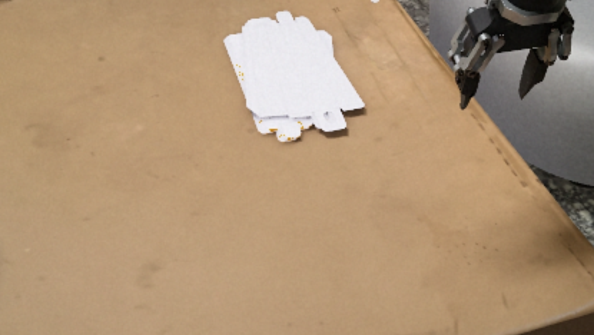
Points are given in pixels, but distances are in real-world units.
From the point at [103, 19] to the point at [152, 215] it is 0.41 metres.
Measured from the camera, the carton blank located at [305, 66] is 1.29 metres away.
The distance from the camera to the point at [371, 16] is 1.39 metres.
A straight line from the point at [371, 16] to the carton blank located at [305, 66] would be 0.16 metres long.
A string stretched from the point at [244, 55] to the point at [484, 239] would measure 0.43 metres.
